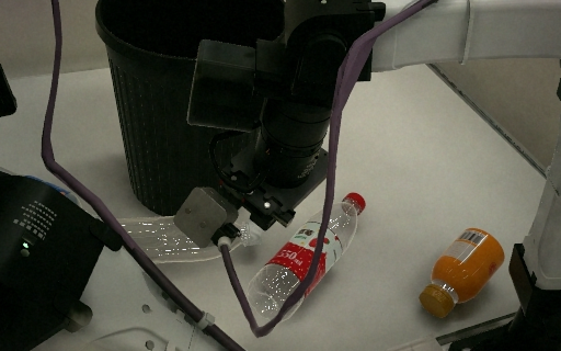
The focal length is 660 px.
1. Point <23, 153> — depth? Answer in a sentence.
It's about 0.99m away.
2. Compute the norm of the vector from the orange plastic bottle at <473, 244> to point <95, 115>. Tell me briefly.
Around 0.63m, point to point.
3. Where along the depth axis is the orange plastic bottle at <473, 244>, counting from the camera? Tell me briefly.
0.82m or so.
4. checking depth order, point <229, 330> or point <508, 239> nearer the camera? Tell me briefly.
Point <229, 330>, by the look of it.
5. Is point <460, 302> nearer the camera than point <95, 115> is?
yes
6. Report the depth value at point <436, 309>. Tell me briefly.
0.81m from the camera.
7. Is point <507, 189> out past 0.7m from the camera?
yes
